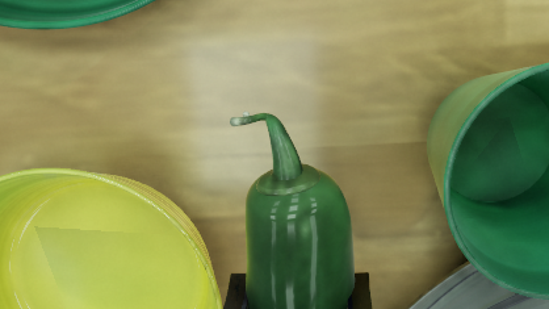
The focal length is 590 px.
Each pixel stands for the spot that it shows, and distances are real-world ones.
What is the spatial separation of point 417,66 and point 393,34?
0.055 ft

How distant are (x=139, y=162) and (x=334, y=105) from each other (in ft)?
0.29

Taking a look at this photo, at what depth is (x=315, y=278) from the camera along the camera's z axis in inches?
6.29

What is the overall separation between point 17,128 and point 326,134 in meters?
0.14

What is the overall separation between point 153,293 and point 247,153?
0.263 ft

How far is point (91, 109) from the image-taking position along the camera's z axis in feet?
0.88

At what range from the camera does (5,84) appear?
0.27 meters

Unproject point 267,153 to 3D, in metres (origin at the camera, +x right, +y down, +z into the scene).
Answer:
(-0.003, 0.000, 0.264)

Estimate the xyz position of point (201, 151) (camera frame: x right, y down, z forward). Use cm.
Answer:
(-3.2, -0.1, 26.6)

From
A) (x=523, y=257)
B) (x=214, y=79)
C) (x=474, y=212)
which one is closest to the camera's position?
(x=523, y=257)

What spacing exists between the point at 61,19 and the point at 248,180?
10.0 centimetres

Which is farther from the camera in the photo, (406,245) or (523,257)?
(406,245)

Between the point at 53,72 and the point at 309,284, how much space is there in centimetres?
16.4

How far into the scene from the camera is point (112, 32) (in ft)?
0.85

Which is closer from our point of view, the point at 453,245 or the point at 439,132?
the point at 439,132

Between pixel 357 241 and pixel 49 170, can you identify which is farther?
pixel 357 241

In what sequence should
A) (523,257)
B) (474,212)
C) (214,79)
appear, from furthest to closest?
1. (214,79)
2. (474,212)
3. (523,257)

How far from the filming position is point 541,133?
0.25 m

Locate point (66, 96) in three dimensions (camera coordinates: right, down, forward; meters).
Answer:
(-0.090, -0.025, 0.267)

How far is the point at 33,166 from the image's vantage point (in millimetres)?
274

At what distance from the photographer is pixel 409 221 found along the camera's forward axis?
0.866ft

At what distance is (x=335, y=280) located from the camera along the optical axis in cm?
16.3

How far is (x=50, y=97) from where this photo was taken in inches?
10.54
